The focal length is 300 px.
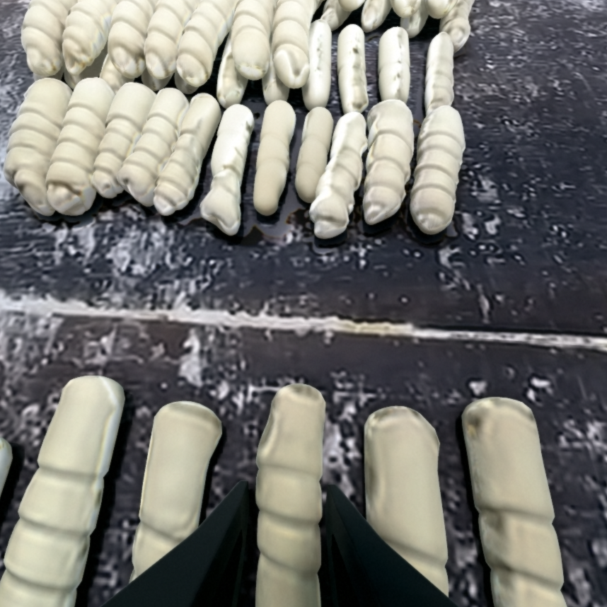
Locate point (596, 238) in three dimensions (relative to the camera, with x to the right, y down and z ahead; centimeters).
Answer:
(14.8, -2.6, 17.7)

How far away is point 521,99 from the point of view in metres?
0.241

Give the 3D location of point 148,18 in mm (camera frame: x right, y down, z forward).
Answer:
(-99, -166, 217)

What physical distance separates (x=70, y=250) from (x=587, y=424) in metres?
0.248

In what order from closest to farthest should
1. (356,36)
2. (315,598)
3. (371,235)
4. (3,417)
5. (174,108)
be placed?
(315,598)
(3,417)
(371,235)
(174,108)
(356,36)

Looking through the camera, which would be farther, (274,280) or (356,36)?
(356,36)

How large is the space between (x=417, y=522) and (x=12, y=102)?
13.00 inches

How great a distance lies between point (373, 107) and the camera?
20.2 cm

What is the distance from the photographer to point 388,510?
8.4 centimetres

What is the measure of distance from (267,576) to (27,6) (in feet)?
1.444

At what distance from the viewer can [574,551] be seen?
0.313 ft

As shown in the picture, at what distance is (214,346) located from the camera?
0.129 metres

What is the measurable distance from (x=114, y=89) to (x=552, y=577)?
1.029 feet

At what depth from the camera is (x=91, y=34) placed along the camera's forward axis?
8.05 inches

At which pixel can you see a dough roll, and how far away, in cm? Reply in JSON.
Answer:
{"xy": [288, 522], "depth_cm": 8.0}

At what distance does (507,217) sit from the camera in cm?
18.2

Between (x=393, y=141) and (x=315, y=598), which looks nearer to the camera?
(x=315, y=598)

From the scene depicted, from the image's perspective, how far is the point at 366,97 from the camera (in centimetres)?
21.3
